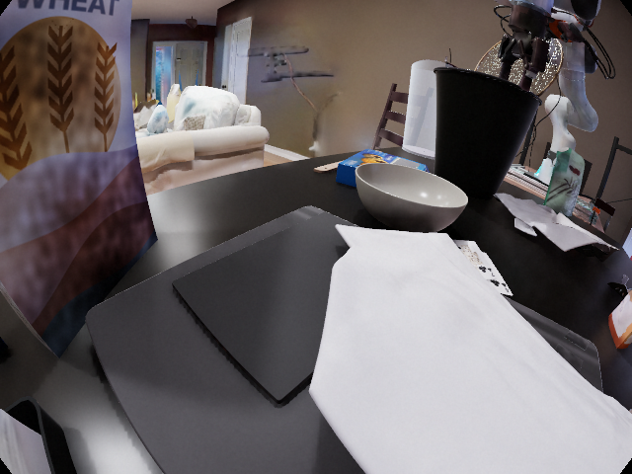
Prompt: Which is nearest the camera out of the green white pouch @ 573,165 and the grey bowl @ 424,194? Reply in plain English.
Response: Closer: the grey bowl

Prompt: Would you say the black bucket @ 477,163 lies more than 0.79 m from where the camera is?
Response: nope

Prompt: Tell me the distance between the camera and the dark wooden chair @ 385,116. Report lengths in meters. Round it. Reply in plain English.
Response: About 1.53 m from the camera.

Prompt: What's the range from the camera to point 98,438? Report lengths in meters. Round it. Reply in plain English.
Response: About 0.09 m from the camera.

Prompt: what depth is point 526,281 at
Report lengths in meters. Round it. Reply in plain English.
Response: Close to 0.28 m.

